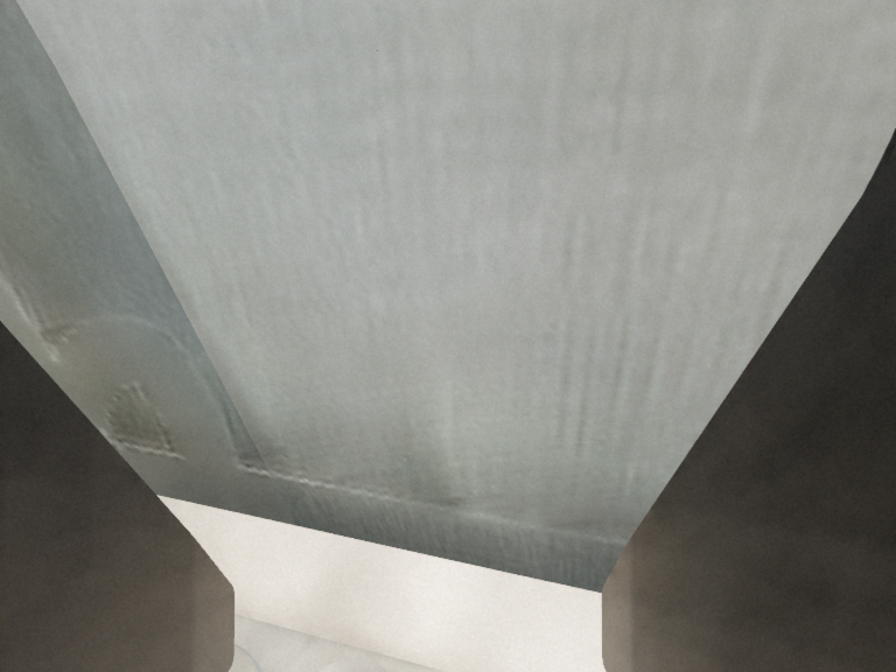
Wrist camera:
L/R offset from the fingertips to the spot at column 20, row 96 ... 13.3 centimeters left
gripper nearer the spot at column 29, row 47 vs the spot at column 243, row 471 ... the spot at column 29, row 47
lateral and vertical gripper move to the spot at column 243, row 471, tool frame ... 10.6 centimeters left and 2.4 centimeters down
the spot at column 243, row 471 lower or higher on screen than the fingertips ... higher
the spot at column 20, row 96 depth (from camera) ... 17.6 centimeters
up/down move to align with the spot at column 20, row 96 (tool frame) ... 12.4 centimeters up
